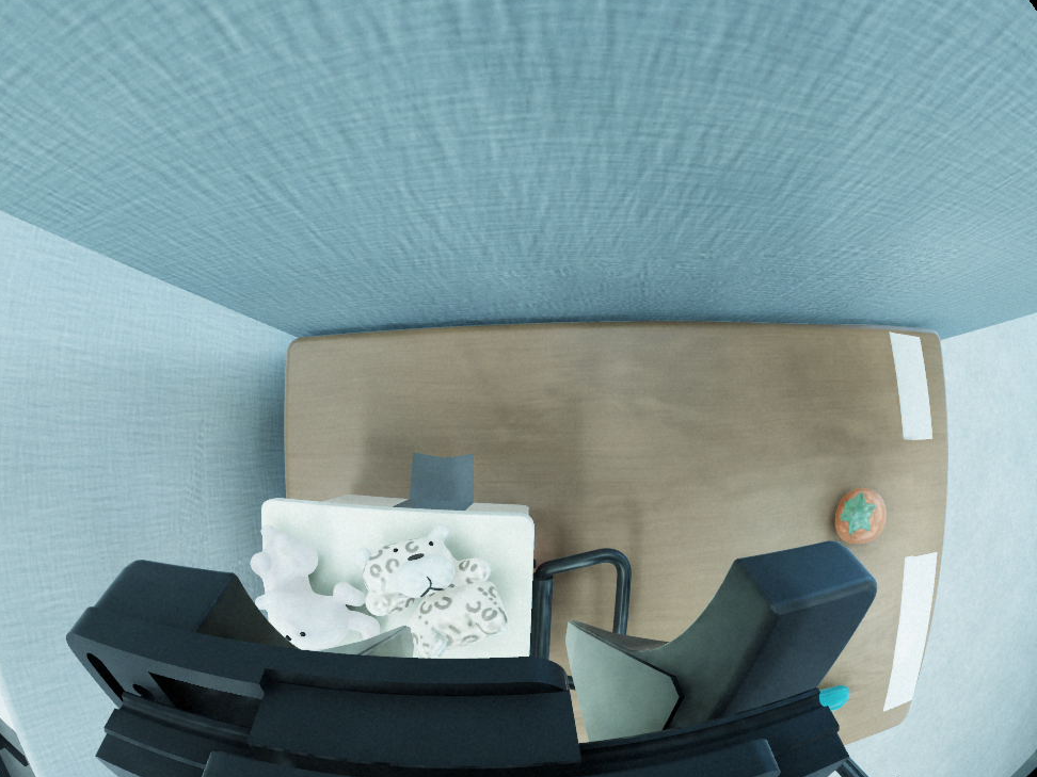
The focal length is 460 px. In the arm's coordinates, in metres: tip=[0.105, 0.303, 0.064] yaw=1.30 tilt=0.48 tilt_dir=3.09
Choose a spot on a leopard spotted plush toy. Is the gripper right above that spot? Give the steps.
Leopard spotted plush toy: pixel (457, 622)
Going straight down, the gripper lands at: (503, 580)
Gap right in the picture ≈ -0.018 m
Gap up in the picture ≈ -0.010 m
Picture right, in the arm's axes = (cos(yaw), sin(yaw)) = (cos(1.30), sin(1.30)) = (0.267, 0.964)
Picture up, in the arm's axes = (-sin(yaw), cos(yaw)) = (-0.964, 0.267)
Move = gap right · picture right + gap up · picture up = -0.018 · (0.267, 0.964) + (-0.010) · (-0.964, 0.267) = (0.005, -0.020) m
Target = tip + move = (0.105, 0.303) + (0.005, -0.020) = (0.110, 0.283) m
Distance to move = √(0.005² + (-0.020)²) = 0.021 m
Lined up (within 0.02 m)? 0.021 ≥ 0.02, so no
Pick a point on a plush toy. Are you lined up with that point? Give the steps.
Plush toy: pixel (287, 608)
Going straight down, the gripper lands at: (503, 580)
Gap right in the picture ≈ -0.099 m
Gap up in the picture ≈ -0.009 m
Picture right, in the arm's axes = (cos(yaw), sin(yaw)) = (cos(1.30), sin(1.30)) = (0.267, 0.964)
Picture up, in the arm's axes = (-sin(yaw), cos(yaw)) = (-0.964, 0.267)
Move = gap right · picture right + gap up · picture up = -0.099 · (0.267, 0.964) + (-0.009) · (-0.964, 0.267) = (-0.018, -0.098) m
Target = tip + move = (0.105, 0.303) + (-0.018, -0.098) = (0.087, 0.205) m
Distance to move = √((-0.018)² + (-0.098)²) = 0.100 m
Lined up (within 0.02 m)? 0.100 ≥ 0.02, so no
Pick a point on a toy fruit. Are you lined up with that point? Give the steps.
Toy fruit: pixel (858, 520)
Going straight down, the gripper lands at: (503, 580)
Gap right in the picture ≈ 0.255 m
Gap up in the picture ≈ -0.004 m
Picture right, in the arm's axes = (cos(yaw), sin(yaw)) = (cos(1.30), sin(1.30)) = (0.267, 0.964)
Picture up, in the arm's axes = (-sin(yaw), cos(yaw)) = (-0.964, 0.267)
Move = gap right · picture right + gap up · picture up = 0.255 · (0.267, 0.964) + (-0.004) · (-0.964, 0.267) = (0.072, 0.245) m
Target = tip + move = (0.105, 0.303) + (0.072, 0.245) = (0.177, 0.548) m
Distance to move = √(0.072² + 0.245²) = 0.255 m
Lined up (within 0.02 m)? 0.255 ≥ 0.02, so no
